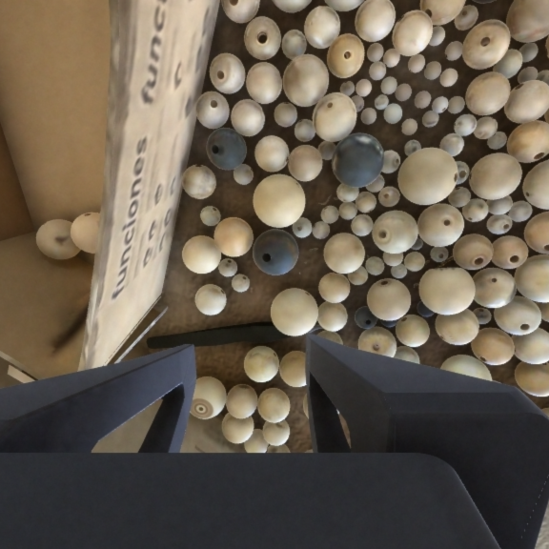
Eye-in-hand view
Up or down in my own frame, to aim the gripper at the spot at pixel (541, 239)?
For pointing at the spot at pixel (541, 239), the required vertical shift in the end effector's frame is up.

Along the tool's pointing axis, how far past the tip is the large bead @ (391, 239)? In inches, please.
3.4 in more.

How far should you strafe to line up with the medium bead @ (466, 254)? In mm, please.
116 mm to the right, approximately.

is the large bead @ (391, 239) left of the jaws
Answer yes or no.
No

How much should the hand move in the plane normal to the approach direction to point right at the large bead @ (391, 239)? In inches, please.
Move 2.8 in to the right and 0.9 in up.

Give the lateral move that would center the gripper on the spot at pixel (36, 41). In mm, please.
I'd say 120 mm to the left.

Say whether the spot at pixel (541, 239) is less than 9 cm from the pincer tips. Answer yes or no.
No

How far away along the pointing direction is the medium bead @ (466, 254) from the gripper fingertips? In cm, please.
Close to 8.7 cm.

